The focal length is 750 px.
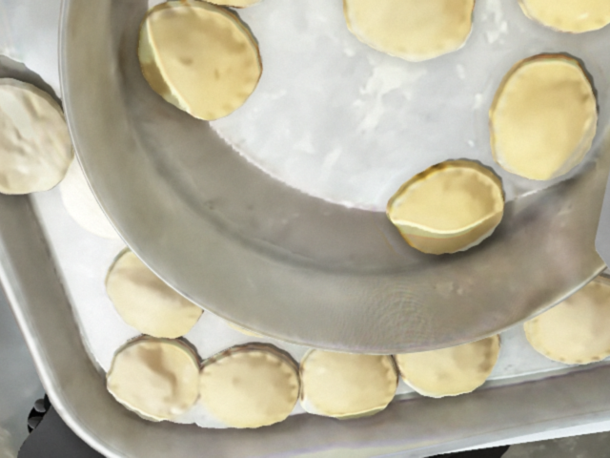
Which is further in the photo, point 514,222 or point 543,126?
point 514,222

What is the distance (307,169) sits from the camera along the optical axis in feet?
1.162

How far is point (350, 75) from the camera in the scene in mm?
333

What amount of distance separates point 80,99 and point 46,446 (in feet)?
3.076

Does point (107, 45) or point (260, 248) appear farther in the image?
point (260, 248)

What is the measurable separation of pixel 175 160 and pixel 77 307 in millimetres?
109

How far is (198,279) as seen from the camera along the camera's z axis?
0.334 m

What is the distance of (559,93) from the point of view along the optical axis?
332 mm

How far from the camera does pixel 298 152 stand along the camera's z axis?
1.147ft

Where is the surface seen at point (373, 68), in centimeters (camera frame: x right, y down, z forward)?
(3.0, -7.0, 33.1)

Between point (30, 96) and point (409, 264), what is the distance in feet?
0.650

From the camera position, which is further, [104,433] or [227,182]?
[104,433]

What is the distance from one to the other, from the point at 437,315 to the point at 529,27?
13.4cm

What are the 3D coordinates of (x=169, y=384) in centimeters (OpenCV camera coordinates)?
(-7.5, 8.5, 41.3)

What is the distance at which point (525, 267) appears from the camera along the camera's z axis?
352mm

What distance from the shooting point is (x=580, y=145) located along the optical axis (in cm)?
34.7

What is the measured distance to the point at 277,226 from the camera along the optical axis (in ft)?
1.210

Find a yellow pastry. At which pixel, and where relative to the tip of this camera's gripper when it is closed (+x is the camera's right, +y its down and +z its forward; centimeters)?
(198, 63), offset (-4.0, -6.5, 24.0)
